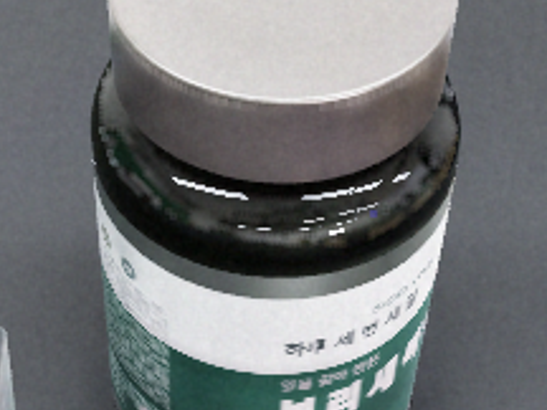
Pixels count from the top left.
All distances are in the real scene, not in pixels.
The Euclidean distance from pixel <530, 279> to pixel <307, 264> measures five inches.
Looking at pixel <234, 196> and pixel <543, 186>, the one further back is pixel <543, 186>.
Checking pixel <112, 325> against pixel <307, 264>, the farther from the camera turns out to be pixel <112, 325>.
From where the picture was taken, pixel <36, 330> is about twelve inches away.
